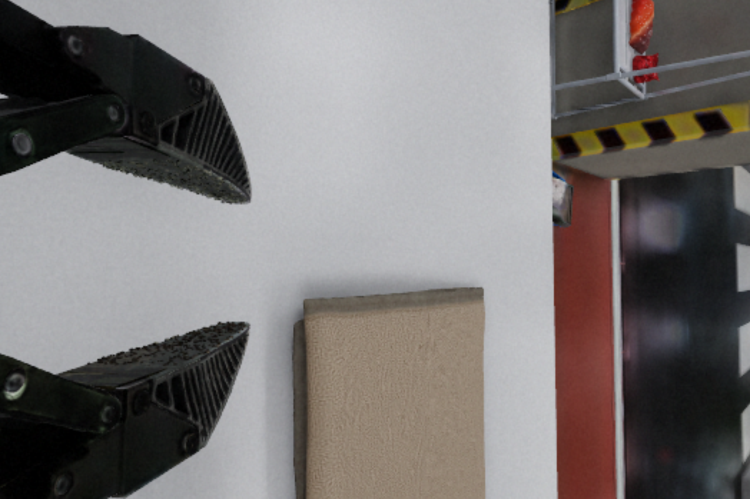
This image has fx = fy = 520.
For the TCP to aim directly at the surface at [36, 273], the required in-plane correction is 110 millimeters to the left and 5 millimeters down.
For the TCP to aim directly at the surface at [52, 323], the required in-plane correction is 106 millimeters to the left and 29 millimeters down.
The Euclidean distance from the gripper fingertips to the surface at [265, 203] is 136 millimeters.
